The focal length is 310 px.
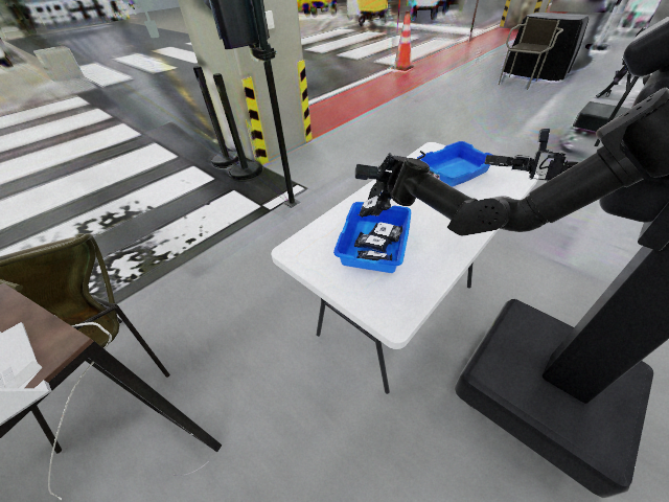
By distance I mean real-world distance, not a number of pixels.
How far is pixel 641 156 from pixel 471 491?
4.315 ft

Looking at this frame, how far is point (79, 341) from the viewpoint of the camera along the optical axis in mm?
712

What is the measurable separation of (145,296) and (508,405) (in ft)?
6.881

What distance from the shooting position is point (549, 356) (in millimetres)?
1352

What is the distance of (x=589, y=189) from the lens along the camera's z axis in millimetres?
621

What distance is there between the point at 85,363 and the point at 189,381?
24.71 inches

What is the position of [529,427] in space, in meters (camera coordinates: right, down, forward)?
(0.733, 0.663, 1.178)

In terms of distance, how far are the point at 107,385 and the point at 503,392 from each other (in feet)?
6.215

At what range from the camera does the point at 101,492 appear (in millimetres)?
1297

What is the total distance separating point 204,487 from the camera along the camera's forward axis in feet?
4.239

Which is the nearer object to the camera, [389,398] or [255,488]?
[255,488]

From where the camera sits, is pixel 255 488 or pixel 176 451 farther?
pixel 176 451

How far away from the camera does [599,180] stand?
0.606 m

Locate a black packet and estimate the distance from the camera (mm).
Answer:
[382, 228], 1201 mm

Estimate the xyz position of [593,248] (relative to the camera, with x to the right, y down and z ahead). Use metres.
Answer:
(1.801, -0.018, 2.180)

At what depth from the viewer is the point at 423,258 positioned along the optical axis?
113.9 centimetres

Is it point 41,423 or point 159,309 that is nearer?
point 41,423

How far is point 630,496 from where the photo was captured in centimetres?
121.6
